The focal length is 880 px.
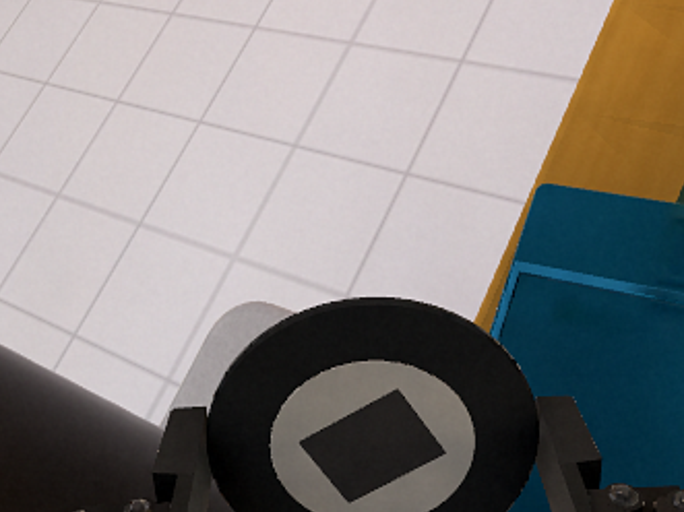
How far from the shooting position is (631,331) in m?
0.28

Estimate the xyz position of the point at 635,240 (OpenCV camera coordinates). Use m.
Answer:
(0.095, -0.005, 0.289)

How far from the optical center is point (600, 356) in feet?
0.91

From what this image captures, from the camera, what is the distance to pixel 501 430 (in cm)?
17.9

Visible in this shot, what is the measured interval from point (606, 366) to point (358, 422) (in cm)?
12.5

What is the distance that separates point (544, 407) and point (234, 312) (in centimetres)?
83.0

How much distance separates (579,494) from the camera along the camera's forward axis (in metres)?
0.16

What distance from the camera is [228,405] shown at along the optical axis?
175 millimetres

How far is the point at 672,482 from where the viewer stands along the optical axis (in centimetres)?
25.5

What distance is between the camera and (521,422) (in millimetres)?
178

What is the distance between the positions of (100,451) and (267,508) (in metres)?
0.24

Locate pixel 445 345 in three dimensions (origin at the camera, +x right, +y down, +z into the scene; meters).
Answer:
(0.019, 0.017, 0.170)

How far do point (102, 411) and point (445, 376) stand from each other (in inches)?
11.55

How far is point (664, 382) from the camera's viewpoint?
0.876 feet
